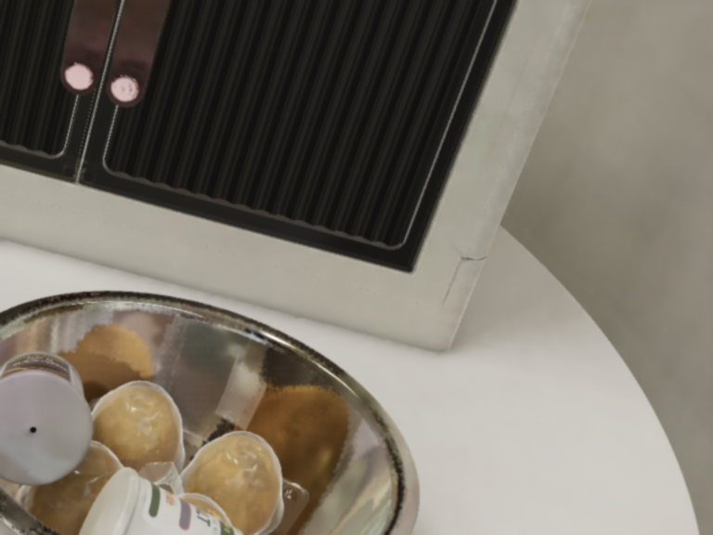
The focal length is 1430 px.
| point-to-point distance the surface at 544,471–the surface at 620,20 | 39.8 cm |
| the surface at 544,471 camera range | 77.8 cm |
| closest between the surface at 667,79 and the surface at 532,345 | the surface at 532,345 |
| the surface at 532,345 distance from the surface at 667,79 | 26.4 cm |
| d(the surface at 612,496, the surface at 589,239) | 36.2 cm |
| the surface at 589,239 distance from viewpoint | 110.7 cm |
| the surface at 612,496/the surface at 620,20 farther from lens | the surface at 620,20 |
